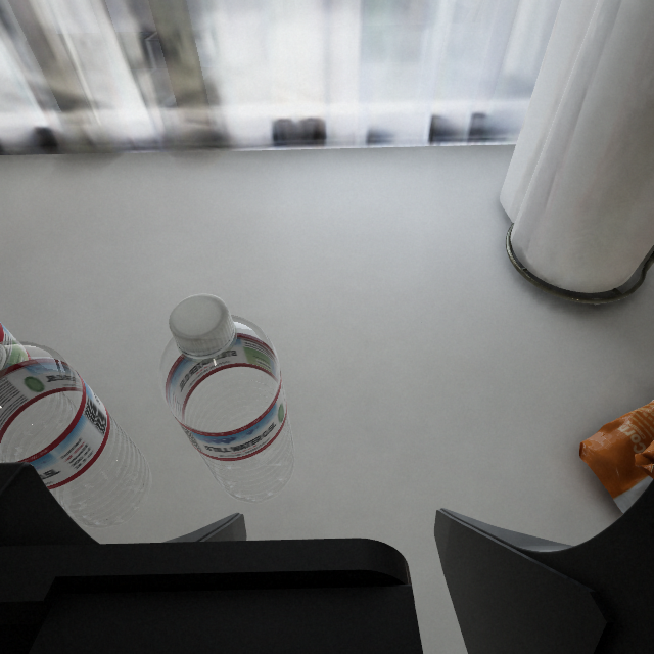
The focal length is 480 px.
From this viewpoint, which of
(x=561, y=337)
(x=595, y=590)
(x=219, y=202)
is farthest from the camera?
(x=219, y=202)

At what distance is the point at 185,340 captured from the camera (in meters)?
0.215

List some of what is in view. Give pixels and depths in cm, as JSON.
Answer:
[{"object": "water bottle", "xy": [237, 446], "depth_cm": 26.5}, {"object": "wire paper towel holder", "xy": [531, 280], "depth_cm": 47.1}]

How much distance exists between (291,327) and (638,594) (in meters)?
0.410

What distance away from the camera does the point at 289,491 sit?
0.369 metres

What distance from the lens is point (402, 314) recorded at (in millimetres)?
469

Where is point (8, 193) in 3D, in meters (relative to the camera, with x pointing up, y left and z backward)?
(0.164, 0.391, -0.591)

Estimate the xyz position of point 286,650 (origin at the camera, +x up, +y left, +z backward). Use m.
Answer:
(-0.024, 0.003, -0.035)

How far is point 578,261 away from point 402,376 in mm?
191

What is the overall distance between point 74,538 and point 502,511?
0.355 m

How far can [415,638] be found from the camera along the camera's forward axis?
3.6 cm

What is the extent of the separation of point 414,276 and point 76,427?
1.136 ft

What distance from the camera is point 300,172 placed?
607mm

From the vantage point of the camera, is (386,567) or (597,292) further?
(597,292)

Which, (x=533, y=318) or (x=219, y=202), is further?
(x=219, y=202)

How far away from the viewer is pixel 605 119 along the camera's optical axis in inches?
13.65

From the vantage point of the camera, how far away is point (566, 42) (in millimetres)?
394

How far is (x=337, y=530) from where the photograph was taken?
1.152 feet
